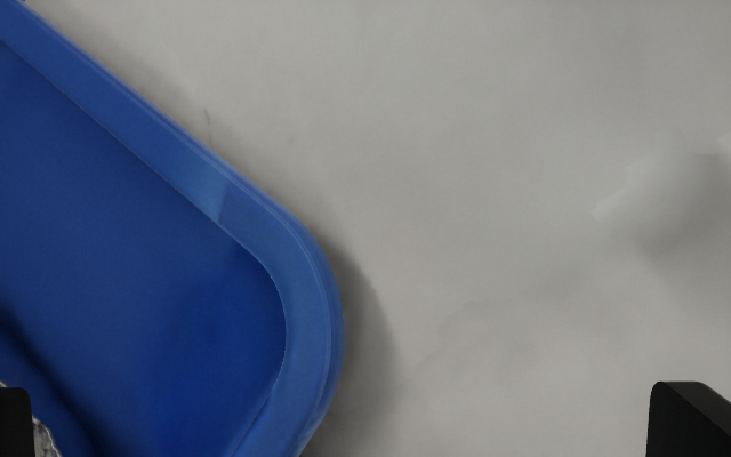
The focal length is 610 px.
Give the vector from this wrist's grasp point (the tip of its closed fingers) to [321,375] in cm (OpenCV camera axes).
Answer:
(-1.0, 1.5, 8.2)

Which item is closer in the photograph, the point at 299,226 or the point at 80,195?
the point at 299,226

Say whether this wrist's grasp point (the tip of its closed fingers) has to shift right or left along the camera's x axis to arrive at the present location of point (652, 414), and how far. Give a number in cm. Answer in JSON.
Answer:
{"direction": "right", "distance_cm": 4.2}

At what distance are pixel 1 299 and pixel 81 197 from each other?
0.231ft

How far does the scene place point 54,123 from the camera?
282mm

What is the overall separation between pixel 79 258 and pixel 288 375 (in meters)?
0.138

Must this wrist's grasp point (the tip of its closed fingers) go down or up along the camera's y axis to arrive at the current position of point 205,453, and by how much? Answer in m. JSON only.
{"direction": "down", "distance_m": 0.058}

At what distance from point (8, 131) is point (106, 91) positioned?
4.16 inches

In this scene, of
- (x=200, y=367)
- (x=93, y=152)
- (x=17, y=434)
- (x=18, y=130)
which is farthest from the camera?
(x=18, y=130)

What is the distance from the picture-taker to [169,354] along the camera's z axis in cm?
24.5

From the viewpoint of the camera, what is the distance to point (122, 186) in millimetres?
261

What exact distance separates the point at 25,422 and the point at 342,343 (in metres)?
0.109

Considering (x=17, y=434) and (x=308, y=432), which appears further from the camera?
(x=308, y=432)

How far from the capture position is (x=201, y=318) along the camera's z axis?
23.9 centimetres

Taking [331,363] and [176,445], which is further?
[176,445]

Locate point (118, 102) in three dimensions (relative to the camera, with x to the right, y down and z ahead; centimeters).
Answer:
(-9.0, -4.6, 22.2)

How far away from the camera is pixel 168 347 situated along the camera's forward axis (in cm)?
24.6

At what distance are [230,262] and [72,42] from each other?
0.107 metres

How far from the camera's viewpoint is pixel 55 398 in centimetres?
26.3

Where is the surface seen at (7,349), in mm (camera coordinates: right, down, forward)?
(-157, 53, 268)

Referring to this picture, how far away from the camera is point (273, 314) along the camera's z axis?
225 mm

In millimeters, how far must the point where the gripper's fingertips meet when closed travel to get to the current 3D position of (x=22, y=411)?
46

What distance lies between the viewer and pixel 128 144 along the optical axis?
21.9 cm

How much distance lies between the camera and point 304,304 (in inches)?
7.23

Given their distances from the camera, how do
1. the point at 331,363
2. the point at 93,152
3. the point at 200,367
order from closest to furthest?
1. the point at 331,363
2. the point at 200,367
3. the point at 93,152

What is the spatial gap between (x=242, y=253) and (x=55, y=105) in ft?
0.418

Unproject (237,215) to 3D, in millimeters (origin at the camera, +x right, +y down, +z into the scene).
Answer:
(-41, -4, 196)
